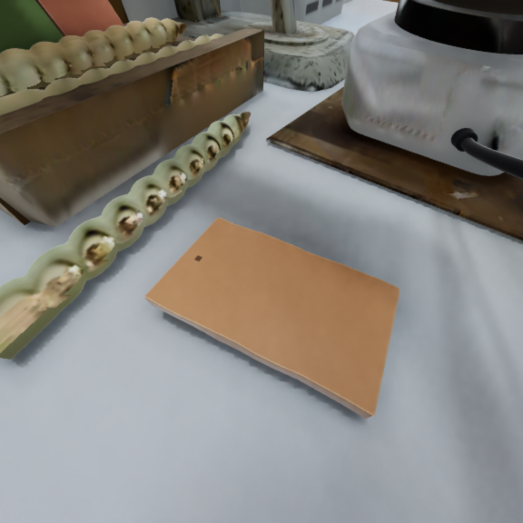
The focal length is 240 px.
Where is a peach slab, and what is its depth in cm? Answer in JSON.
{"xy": [296, 311], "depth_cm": 9.1}
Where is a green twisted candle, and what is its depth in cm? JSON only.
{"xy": [4, 314], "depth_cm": 8.4}
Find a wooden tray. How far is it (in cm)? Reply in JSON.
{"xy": [4, 152], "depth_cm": 10.0}
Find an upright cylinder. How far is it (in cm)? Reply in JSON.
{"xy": [281, 15], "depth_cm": 27.7}
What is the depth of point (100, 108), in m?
0.124
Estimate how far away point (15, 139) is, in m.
0.101
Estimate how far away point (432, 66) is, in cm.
13.8
